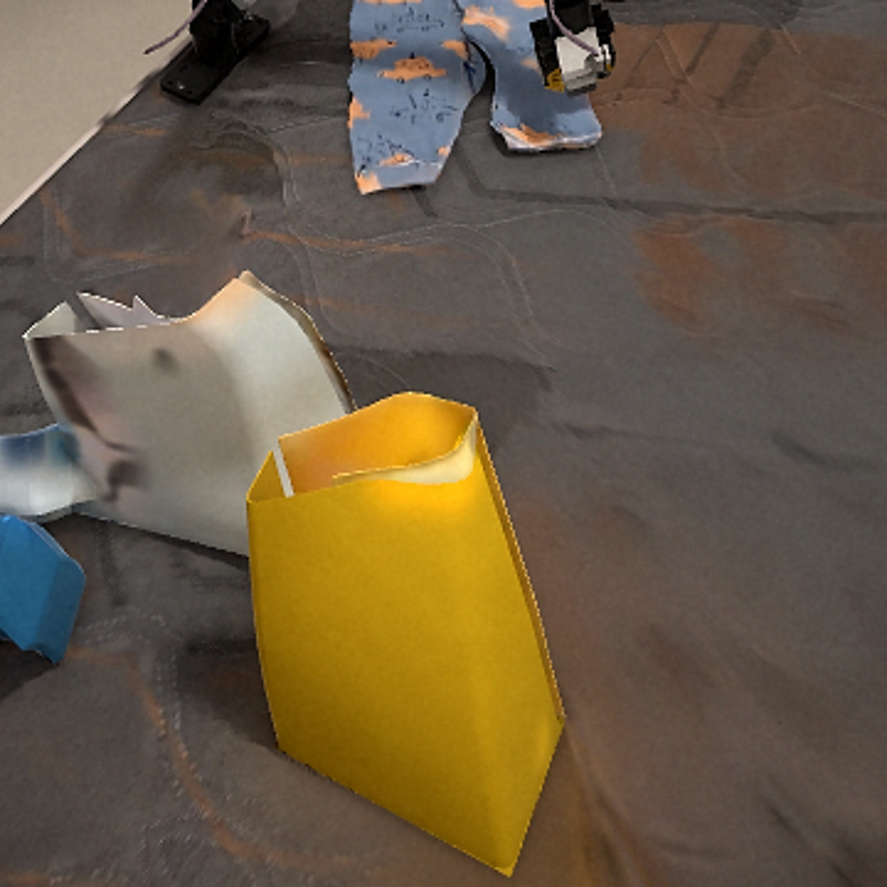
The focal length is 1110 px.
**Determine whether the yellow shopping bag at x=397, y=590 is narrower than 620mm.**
Yes.

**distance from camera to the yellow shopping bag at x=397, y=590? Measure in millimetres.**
The yellow shopping bag at x=397, y=590 lies at roughly 1038mm from the camera.

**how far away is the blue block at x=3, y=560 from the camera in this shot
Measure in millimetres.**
The distance from the camera to the blue block at x=3, y=560 is 1112mm.

